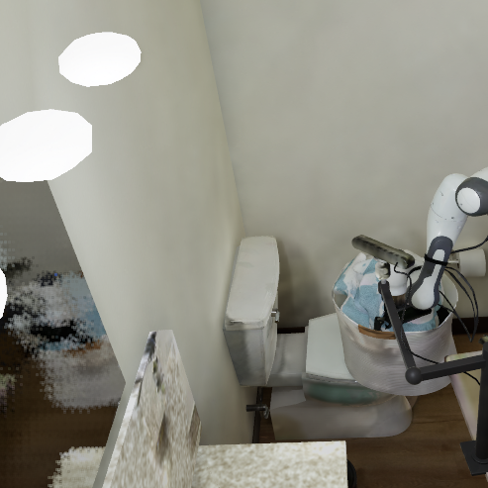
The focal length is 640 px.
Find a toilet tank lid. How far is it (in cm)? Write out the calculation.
Position in the image: (261, 257)
Opposite edges: (232, 279), (277, 288)
Apparent span = √((277 - 232)² + (288 - 279)²) = 46 px
Actual span ≈ 17.0 cm
Depth = focal length × actual span / apparent span = 640 × 17.0 / 46 = 236.5 cm
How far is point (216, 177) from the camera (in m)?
2.29
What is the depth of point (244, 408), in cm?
250.0
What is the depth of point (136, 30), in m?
1.51
